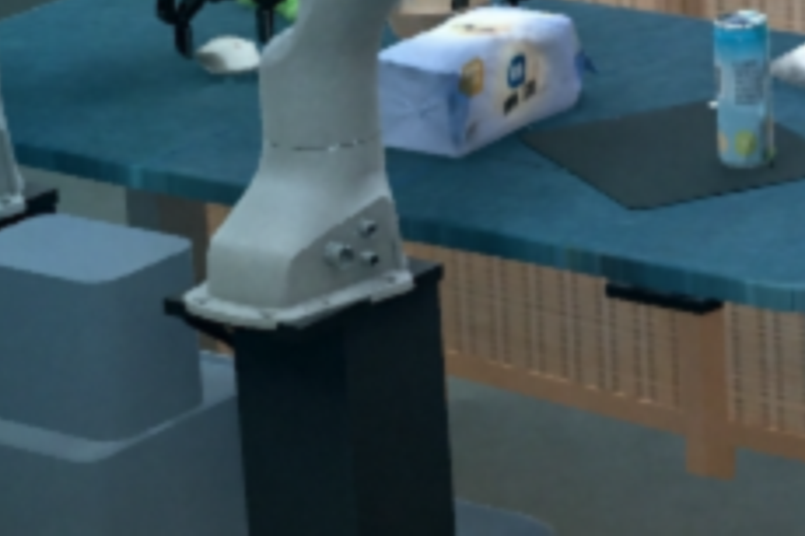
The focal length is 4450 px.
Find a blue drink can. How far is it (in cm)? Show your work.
Position in the image: (743, 57)
Opposite edges: (740, 10), (747, 167)
Size in pixels = √((747 − 740)² + (167 − 10)²) = 157 px
Real size ≈ 15.8 cm
Distance = focal length × real size / size in pixels = 4450 × 15.8 / 157 = 447.8 cm
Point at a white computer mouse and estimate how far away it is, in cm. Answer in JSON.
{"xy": [215, 57], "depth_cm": 488.3}
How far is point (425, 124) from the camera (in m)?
4.571
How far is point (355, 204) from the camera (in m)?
4.118
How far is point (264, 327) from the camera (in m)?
4.057
